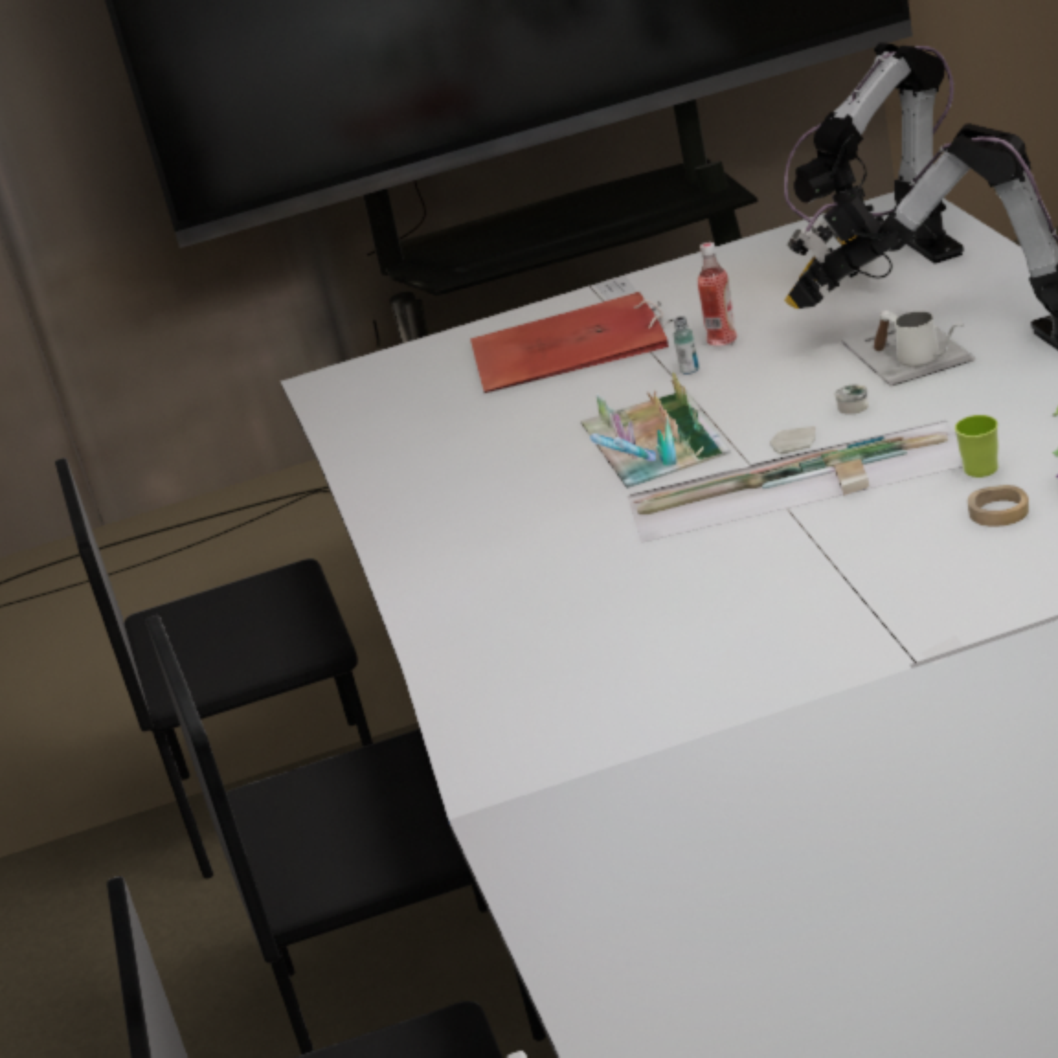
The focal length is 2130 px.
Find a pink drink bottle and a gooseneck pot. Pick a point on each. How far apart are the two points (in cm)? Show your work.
Pink drink bottle: at (715, 285), depth ≈ 432.2 cm
Gooseneck pot: at (910, 346), depth ≈ 406.3 cm
Gap across the image ≈ 36.0 cm
Depth gap = 432.2 - 406.3 = 25.9 cm
Total distance = √(gap across the image² + depth gap²) = √(36.0² + 25.9²) = 44.3 cm
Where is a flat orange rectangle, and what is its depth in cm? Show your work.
Location: (629, 337)
Opposite edges: (476, 364), (663, 317)
Size in pixels = √((663 - 476)² + (364 - 317)²) = 193 px
Real size ≈ 41.1 cm
Distance from the camera = focal length × real size / size in pixels = 2130 × 41.1 / 193 = 453.6 cm
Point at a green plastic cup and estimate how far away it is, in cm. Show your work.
Location: (978, 456)
Opposite edges: (977, 415), (977, 477)
Size in pixels = 477 - 415 = 62 px
Real size ≈ 10.8 cm
Distance from the camera = focal length × real size / size in pixels = 2130 × 10.8 / 62 = 371.0 cm
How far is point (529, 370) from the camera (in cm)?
449.3
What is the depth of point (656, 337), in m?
4.466
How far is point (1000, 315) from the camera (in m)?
4.210
